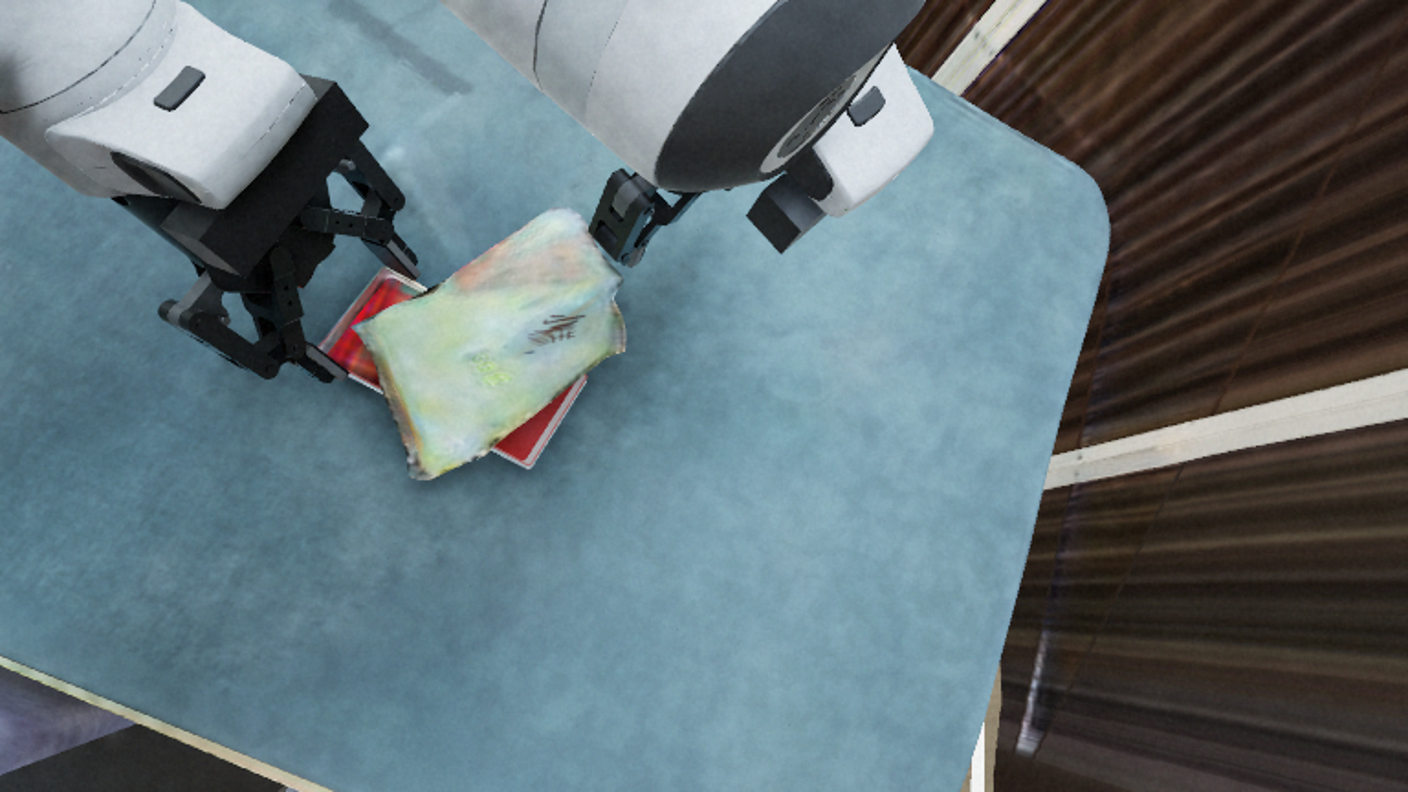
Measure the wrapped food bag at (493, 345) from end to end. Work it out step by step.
Actual size ≈ 16.9 cm
Edge pixels: (388, 408), (618, 271)
Apparent size = √((618 − 388)² + (408 − 271)²) = 268 px
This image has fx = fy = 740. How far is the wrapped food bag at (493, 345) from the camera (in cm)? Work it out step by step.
Distance = focal length × actual size / apparent size = 740 × 16.9 / 268 = 46.7 cm
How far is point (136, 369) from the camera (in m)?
0.46
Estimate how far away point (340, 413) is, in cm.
48.1
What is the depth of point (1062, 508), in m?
1.01
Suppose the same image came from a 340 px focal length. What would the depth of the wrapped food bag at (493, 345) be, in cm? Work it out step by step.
Distance = focal length × actual size / apparent size = 340 × 16.9 / 268 = 21.4 cm
